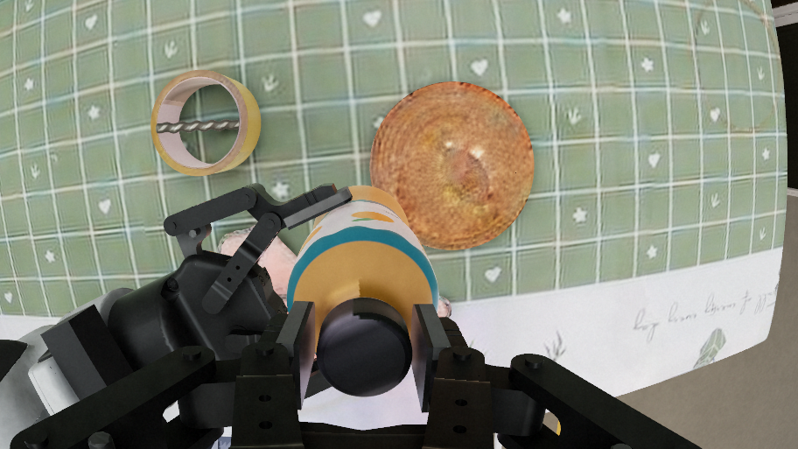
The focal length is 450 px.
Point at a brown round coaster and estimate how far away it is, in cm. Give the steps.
Pixel: (468, 133)
Edge pixels: (401, 99), (509, 226)
Size in pixels = sqrt((509 - 401)^2 + (226 - 99)^2) = 167 px
Real size: about 15.5 cm
Distance = focal length * real size / size in pixels = 450 * 15.5 / 167 = 41.8 cm
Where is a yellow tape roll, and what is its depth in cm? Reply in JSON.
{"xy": [180, 92], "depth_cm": 37.4}
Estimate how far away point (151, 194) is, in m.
0.41
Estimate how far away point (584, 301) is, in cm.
41.9
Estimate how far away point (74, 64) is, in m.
0.40
